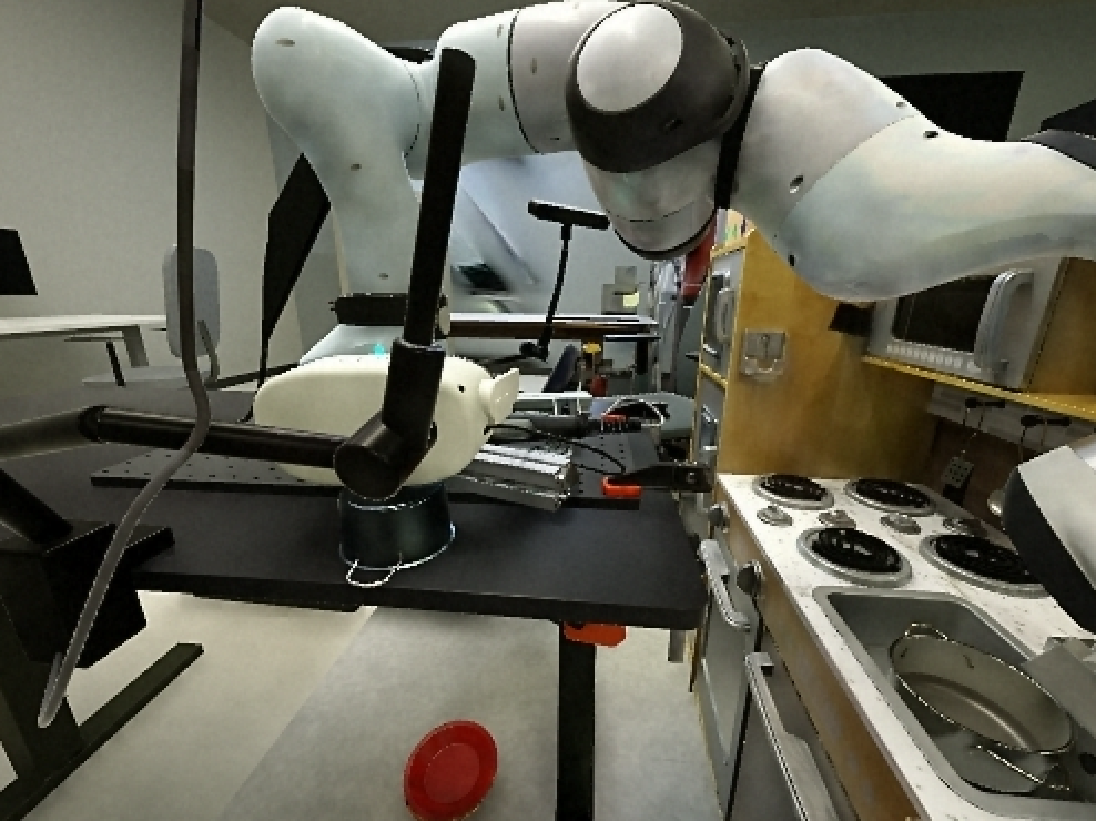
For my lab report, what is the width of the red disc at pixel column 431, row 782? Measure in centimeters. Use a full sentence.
The red disc at pixel column 431, row 782 has a width of 17.8 cm.
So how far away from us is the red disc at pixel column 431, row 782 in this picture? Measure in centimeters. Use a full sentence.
In this image, the depth of the red disc at pixel column 431, row 782 is roughly 83.7 cm.
